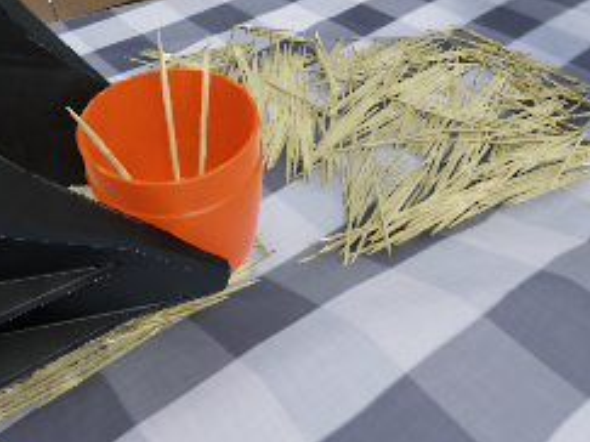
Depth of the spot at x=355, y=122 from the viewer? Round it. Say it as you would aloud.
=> Eleven inches.
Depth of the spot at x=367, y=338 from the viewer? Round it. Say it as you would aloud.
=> Six inches.
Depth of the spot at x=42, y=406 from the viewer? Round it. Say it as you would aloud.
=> Six inches.
